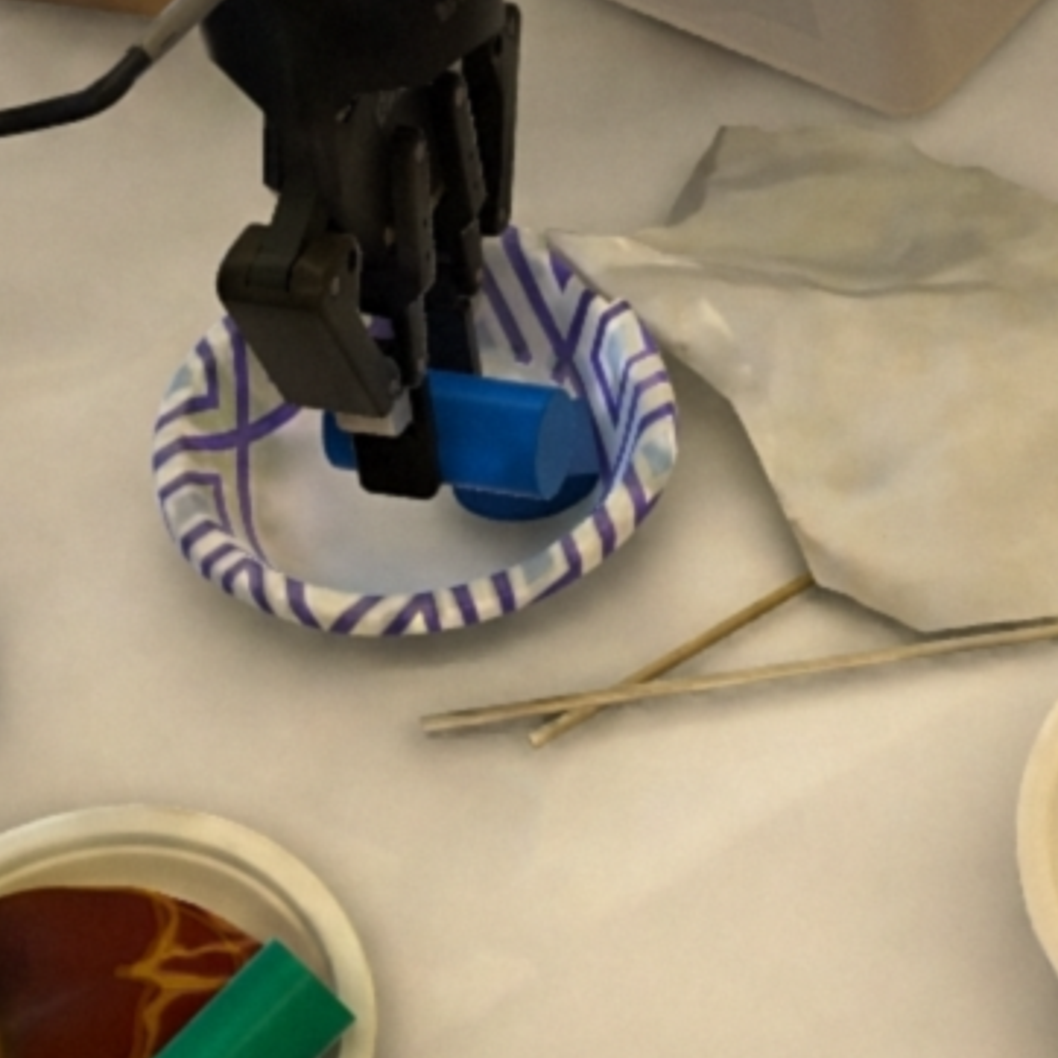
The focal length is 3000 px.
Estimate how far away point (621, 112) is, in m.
0.94
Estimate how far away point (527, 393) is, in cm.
76.9
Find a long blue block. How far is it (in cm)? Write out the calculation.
Position in the image: (495, 451)
Edge pixels: (435, 427), (572, 446)
Size in the image = sqrt((572 - 435)**2 + (446 - 427)**2) = 138 px
True size ~ 3.8 cm
Distance from the camera = focal length * true size / size in the image = 3000 * 3.8 / 138 = 82.6 cm
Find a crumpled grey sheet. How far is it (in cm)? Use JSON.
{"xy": [989, 299], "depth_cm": 86.0}
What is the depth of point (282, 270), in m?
0.69
